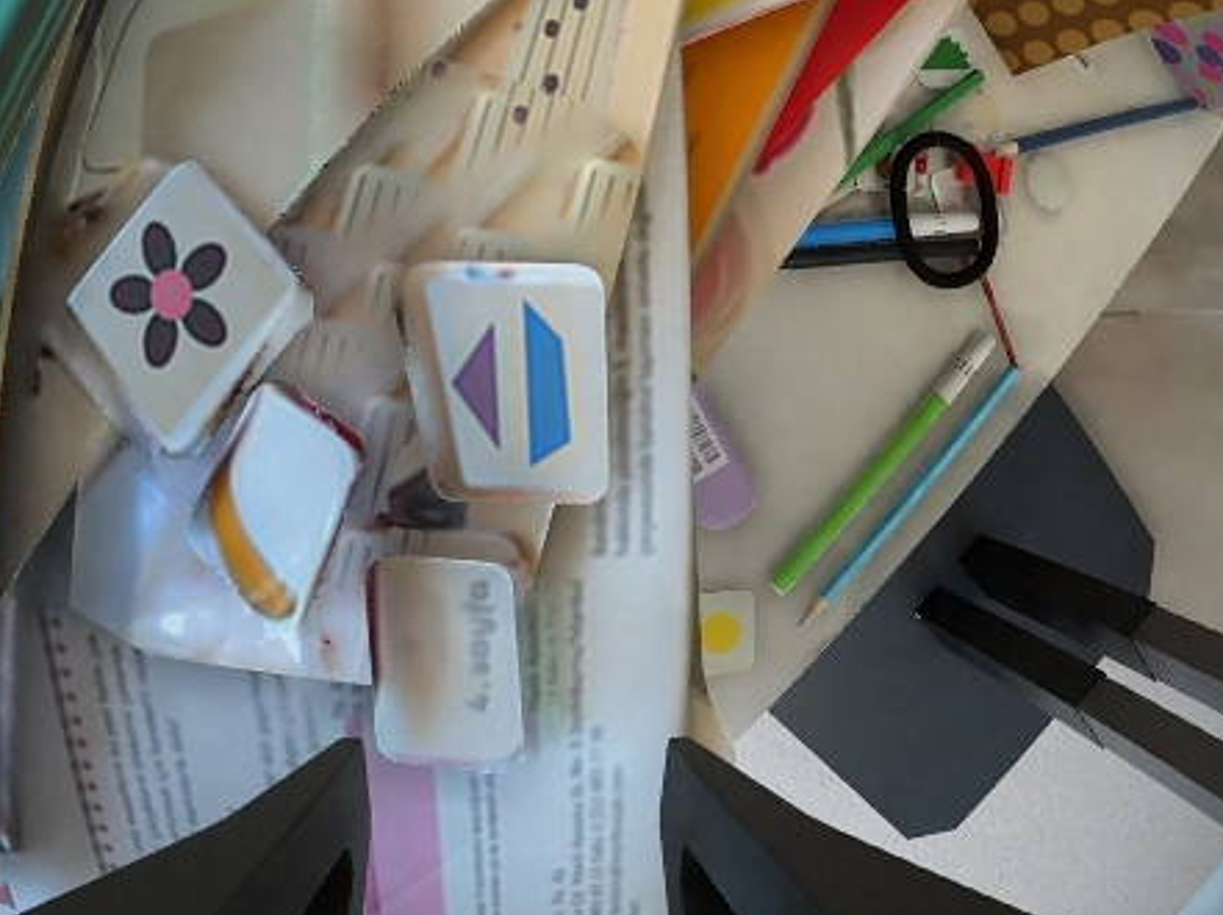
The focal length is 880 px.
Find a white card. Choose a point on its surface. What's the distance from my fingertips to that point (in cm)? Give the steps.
Where the fingertips would meet: pixel (515, 780), depth ≈ 11.1 cm
White card: pixel (428, 636), depth ≈ 13.9 cm
Ahead = object depth - fingertip depth = 13.9 - 11.1 = 2.8 cm
Right of the fingertips ≈ -1.4 cm
Down from the fingertips ≈ -1.6 cm
Straight-line distance = √(ahead² + right² + down²) = √(2.8² + (-1.4)² + (-1.6)²) = 3.5 cm
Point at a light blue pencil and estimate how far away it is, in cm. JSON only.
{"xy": [980, 411], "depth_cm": 35.9}
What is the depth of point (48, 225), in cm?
12.5
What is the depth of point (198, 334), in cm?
12.8
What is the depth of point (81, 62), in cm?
11.6
